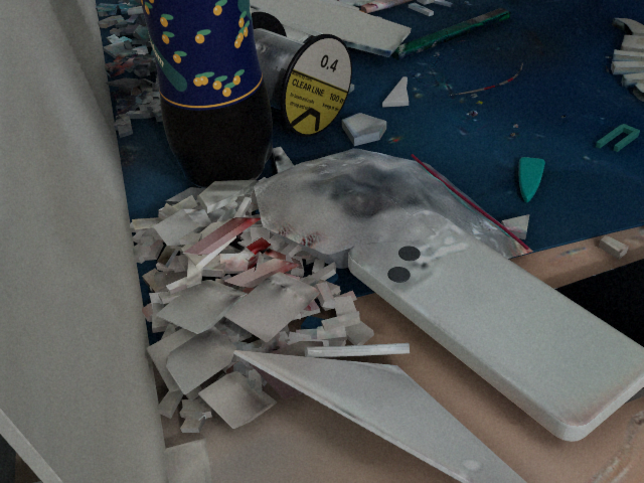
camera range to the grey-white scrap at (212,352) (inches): 13.7
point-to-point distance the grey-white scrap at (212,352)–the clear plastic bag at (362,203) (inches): 4.9
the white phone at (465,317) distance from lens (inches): 13.6
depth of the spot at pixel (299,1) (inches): 24.0
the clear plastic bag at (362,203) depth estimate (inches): 16.4
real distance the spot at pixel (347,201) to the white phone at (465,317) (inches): 4.1
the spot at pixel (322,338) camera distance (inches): 14.3
